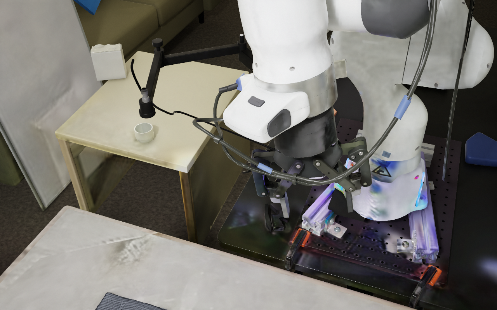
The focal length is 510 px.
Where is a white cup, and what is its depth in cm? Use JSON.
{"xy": [144, 134], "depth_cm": 172.2}
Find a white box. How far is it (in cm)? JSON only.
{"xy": [110, 60], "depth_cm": 201.8}
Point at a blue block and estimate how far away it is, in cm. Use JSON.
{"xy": [483, 152], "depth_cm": 121.7}
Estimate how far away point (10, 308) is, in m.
0.914
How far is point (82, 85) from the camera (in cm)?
227.8
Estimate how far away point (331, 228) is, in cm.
105.0
